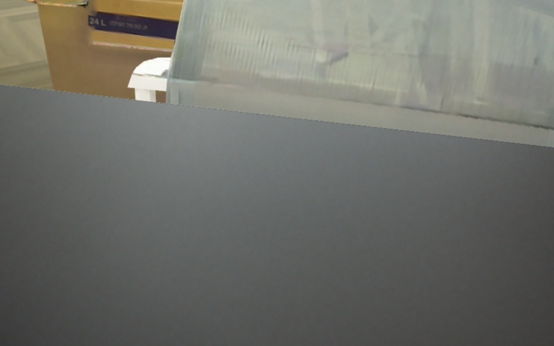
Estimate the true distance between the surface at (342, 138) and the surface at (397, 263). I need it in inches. 5.9 inches
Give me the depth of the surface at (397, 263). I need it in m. 0.365 meters
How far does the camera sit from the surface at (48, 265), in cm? 35.4 centimeters
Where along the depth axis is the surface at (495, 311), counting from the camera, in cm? 33.4 centimeters
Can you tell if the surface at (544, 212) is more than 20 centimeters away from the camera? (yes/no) yes
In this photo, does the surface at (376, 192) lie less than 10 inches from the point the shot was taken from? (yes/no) no
